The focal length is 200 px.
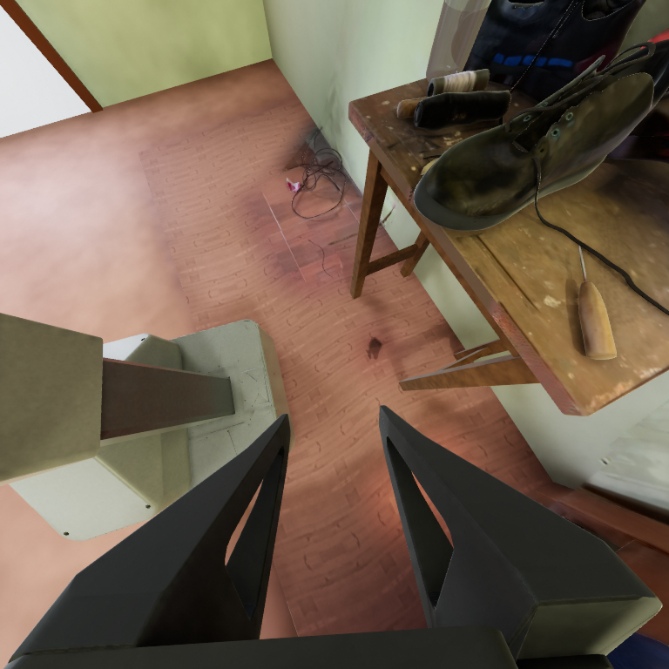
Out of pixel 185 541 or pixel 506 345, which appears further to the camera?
pixel 506 345

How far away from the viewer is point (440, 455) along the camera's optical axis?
60 millimetres

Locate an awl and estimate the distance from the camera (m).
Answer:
[595,334], 0.222 m

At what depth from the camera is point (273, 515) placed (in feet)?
0.26

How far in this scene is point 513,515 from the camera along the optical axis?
0.131 feet

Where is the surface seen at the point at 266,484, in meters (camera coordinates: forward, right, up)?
(0.086, -0.029, -0.064)

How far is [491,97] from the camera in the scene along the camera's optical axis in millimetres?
313

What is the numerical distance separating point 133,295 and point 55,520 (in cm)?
93.8

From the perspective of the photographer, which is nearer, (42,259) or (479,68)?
(479,68)

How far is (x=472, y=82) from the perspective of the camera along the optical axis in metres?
0.34

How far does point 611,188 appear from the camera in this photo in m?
0.30

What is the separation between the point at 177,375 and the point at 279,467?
18.95 inches

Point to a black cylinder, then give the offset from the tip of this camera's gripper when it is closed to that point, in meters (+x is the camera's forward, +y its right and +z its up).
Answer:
[461, 112], offset (0.206, 0.196, 0.389)

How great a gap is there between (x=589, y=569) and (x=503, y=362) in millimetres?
392

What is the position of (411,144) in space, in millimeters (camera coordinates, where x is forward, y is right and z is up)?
(333, 126, 312)

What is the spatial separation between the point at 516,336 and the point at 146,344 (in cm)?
83.4

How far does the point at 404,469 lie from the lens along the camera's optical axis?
0.284 ft

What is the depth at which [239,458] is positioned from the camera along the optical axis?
68 millimetres

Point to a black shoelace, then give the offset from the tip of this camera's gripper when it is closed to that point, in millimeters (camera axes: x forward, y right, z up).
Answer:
[610,263], offset (149, 350, 135)

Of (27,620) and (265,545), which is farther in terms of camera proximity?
(27,620)
